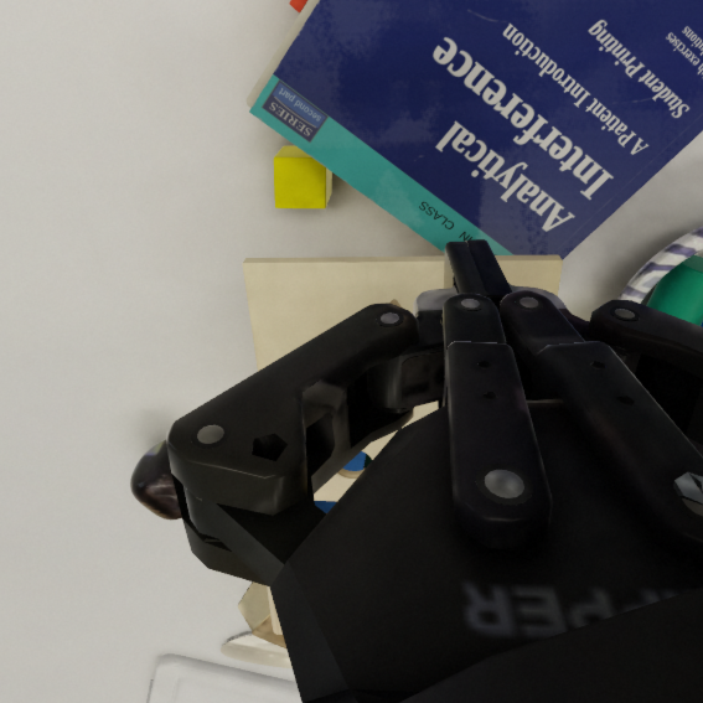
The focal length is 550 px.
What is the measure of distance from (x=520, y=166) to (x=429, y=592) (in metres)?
0.24

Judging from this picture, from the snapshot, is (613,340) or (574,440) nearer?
(574,440)

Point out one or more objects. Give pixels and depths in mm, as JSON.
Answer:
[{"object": "book", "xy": [579, 41], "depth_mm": 233}, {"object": "white plastic lid", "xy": [194, 697], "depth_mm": 675}]

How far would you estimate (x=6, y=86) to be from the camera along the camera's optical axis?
0.30 metres

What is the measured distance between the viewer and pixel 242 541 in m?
0.09

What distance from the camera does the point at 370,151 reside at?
26.7 centimetres

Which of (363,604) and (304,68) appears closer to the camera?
(363,604)

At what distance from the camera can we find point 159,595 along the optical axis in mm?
579

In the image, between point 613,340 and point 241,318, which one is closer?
point 613,340

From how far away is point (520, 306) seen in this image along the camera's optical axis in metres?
0.12

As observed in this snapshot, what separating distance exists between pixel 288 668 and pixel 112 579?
21.2 centimetres

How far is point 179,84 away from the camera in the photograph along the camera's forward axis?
29.4 centimetres

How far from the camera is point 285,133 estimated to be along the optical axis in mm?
263

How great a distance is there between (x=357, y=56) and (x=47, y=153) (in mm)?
209

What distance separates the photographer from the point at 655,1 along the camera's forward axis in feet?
0.73

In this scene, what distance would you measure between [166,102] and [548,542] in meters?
0.31

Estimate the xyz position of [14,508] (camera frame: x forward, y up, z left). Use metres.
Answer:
(0.520, -0.137, 0.308)

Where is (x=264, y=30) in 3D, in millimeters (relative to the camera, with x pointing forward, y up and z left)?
(275, 175, 47)
